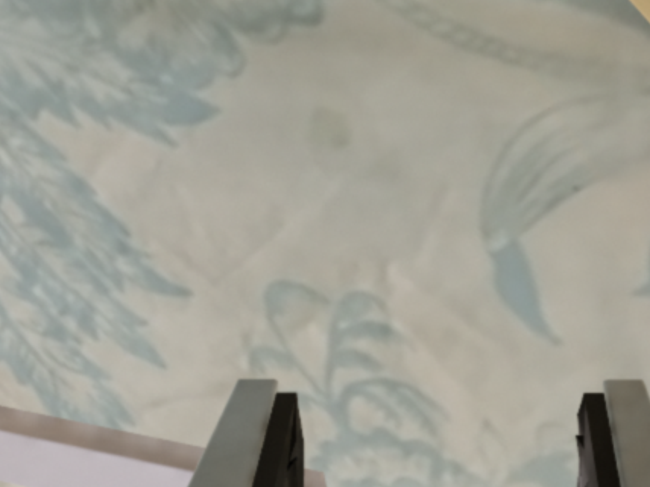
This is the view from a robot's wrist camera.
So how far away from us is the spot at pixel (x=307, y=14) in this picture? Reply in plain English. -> I'd estimate 27.9 centimeters.
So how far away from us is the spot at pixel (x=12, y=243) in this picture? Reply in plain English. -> I'd estimate 34.4 centimeters.
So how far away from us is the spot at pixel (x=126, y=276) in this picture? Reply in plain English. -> I'd estimate 33.5 centimeters.
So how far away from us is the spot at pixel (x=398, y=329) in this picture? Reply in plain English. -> I'd estimate 31.2 centimeters.
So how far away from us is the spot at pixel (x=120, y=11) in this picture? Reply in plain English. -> I'd estimate 29.7 centimeters.
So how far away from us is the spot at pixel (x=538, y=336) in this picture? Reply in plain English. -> I'd estimate 29.8 centimeters.
